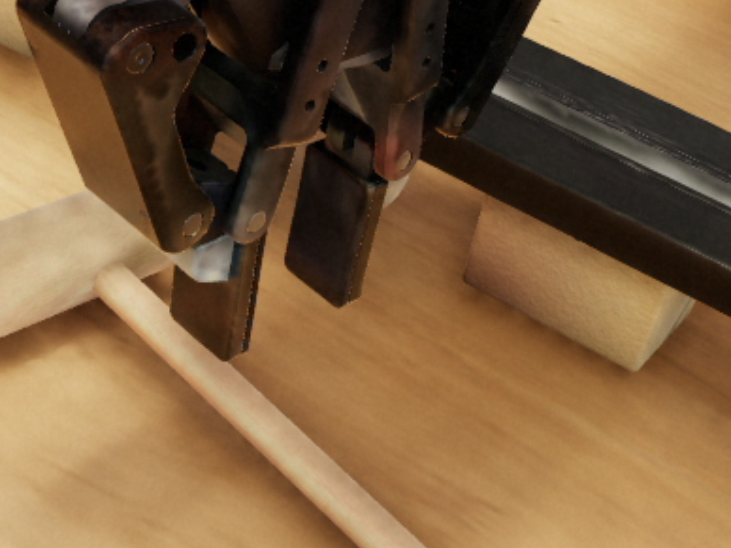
the long black slab @ (603, 209) depth estimate (inches)	15
measured depth of the point at (694, 283) (inches)	15
the point at (298, 513) depth from viewpoint (inches)	14
sensor-to-point at (117, 503) distance (inches)	14
range to the point at (129, 526) (inches)	14
distance camera to the point at (522, 157) (inches)	16
sensor-to-point at (221, 456) distance (inches)	14
measured depth of the point at (334, 428) (inches)	15
